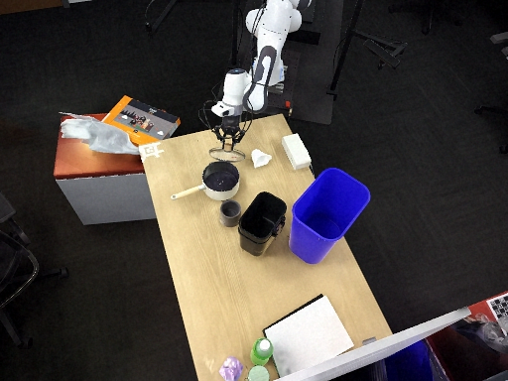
Question: I want to know how far the white pot at (216, 184) is from the clear glass lid at (218, 152).
Answer: 14 cm

Question: What's the blue paper recycling bin at (329, 214)'s width?
Answer: 20 cm

Question: Longest visible extent of the blue paper recycling bin at (329, 214)?
Answer: 39 cm

Question: How much distance separates the camera from the clear glass lid at (218, 152)?
Answer: 181 cm

Question: How far do you reckon the crumpled white sheet at (87, 130) is from the green bottle at (262, 343)?
Answer: 121 cm

Question: The green bottle at (262, 343) and the blue paper recycling bin at (329, 214): which one is nearer to the camera?
Answer: the green bottle

